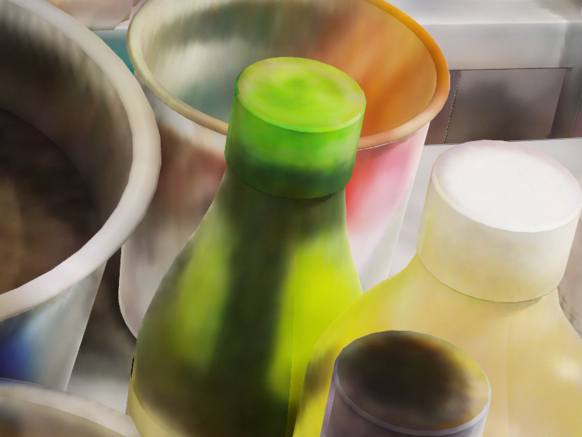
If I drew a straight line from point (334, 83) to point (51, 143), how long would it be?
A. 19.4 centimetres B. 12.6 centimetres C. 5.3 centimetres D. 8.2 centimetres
A
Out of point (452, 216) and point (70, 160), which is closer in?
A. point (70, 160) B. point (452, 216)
B
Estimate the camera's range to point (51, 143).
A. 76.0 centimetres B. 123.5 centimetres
A
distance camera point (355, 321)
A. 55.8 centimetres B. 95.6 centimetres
A
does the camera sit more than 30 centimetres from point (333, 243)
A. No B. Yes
B
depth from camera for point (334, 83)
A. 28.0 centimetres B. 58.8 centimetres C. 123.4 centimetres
B
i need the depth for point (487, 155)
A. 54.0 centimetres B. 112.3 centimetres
A
